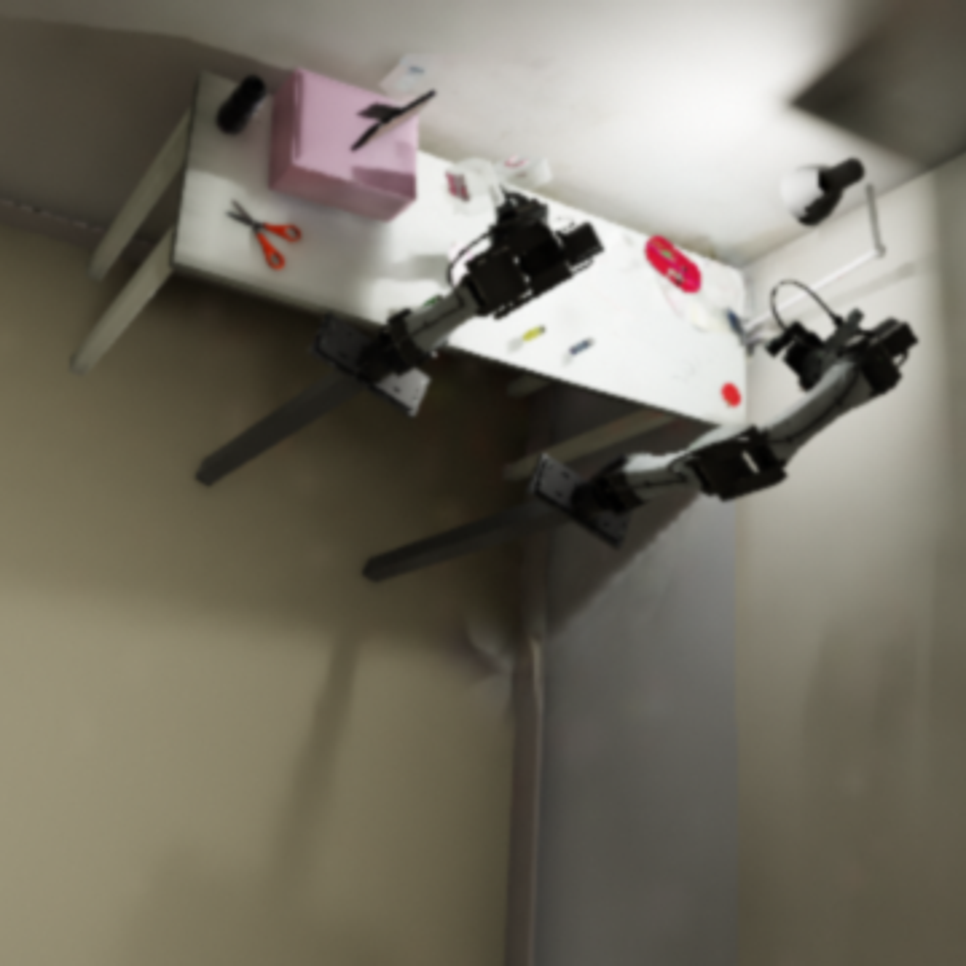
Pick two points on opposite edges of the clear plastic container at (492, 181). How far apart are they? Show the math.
Physical size ≈ 16.0 cm
Edge pixels: (450, 192), (547, 168)
Size in pixels = sqrt((547 - 450)^2 + (192 - 168)^2) = 100 px
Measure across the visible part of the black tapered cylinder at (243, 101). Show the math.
Physical size ≈ 11.0 cm
Edge pixels: (222, 131), (260, 78)
Size in pixels = sqrt((260 - 222)^2 + (131 - 78)^2) = 65 px
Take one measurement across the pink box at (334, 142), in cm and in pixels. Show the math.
Physical size ≈ 24.9 cm
Edge pixels: (271, 125), (415, 166)
Size in pixels = sqrt((415 - 271)^2 + (166 - 125)^2) = 150 px
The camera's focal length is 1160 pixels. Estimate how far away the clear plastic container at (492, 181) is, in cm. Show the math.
Depth = focal length * physical size / size in pixels = 1160 * 16.0 / 100 = 185.6 cm
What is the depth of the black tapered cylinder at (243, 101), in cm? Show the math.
Depth = focal length * physical size / size in pixels = 1160 * 11.0 / 65 = 196.3 cm
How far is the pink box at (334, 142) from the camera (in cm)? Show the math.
Depth = focal length * physical size / size in pixels = 1160 * 24.9 / 150 = 192.6 cm
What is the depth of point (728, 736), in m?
2.217
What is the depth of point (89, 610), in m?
2.427
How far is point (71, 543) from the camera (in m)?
2.440
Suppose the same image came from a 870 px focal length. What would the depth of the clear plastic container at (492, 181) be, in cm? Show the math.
Depth = focal length * physical size / size in pixels = 870 * 16.0 / 100 = 139.2 cm
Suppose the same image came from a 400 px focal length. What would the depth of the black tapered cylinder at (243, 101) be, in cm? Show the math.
Depth = focal length * physical size / size in pixels = 400 * 11.0 / 65 = 67.7 cm
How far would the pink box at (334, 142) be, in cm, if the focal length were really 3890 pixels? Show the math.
Depth = focal length * physical size / size in pixels = 3890 * 24.9 / 150 = 645.7 cm
